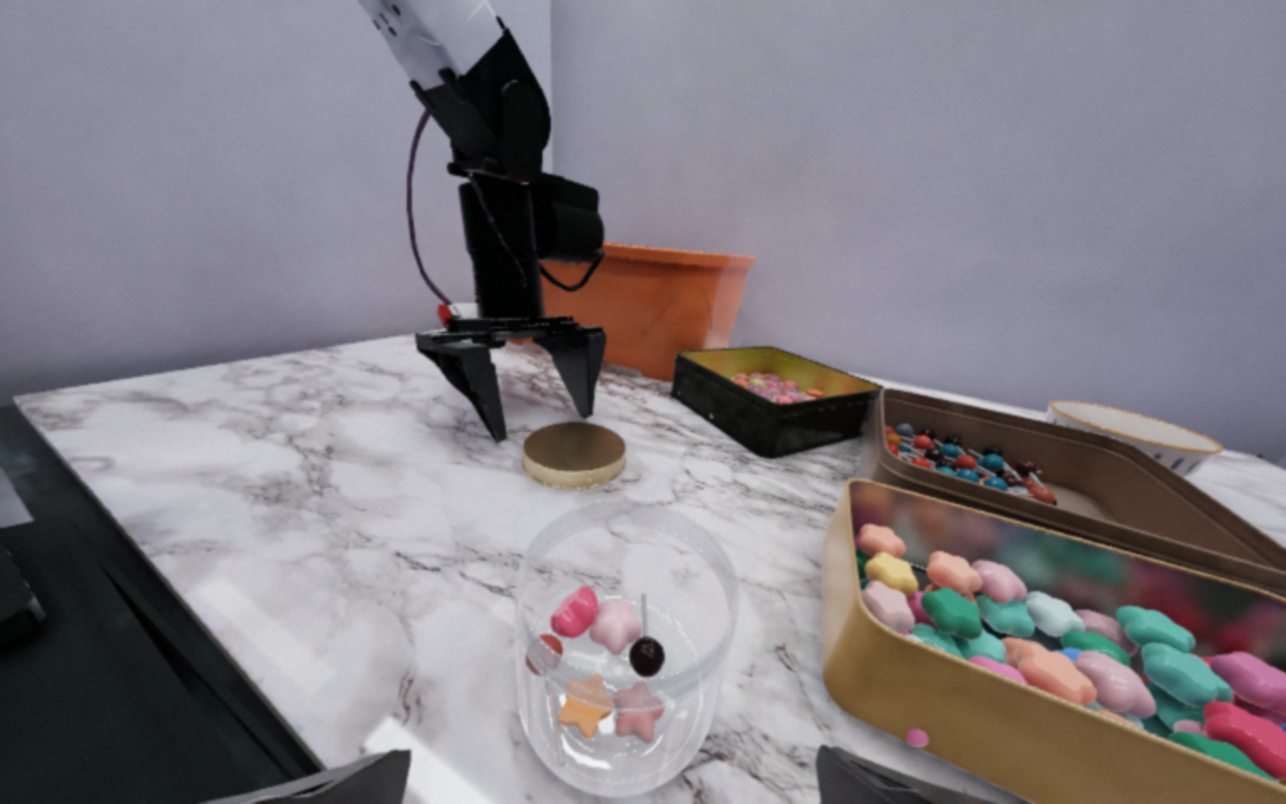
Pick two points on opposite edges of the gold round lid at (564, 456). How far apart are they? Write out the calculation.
True size ≈ 7.8 cm
Opposite edges: (522, 456), (624, 456)
Apparent size = 624 - 522 = 102 px
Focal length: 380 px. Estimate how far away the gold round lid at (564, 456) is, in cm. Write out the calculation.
Distance = focal length × true size / apparent size = 380 × 7.8 / 102 = 29.1 cm
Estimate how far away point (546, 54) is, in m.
0.749
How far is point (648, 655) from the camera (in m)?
0.155
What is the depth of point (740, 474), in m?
0.320
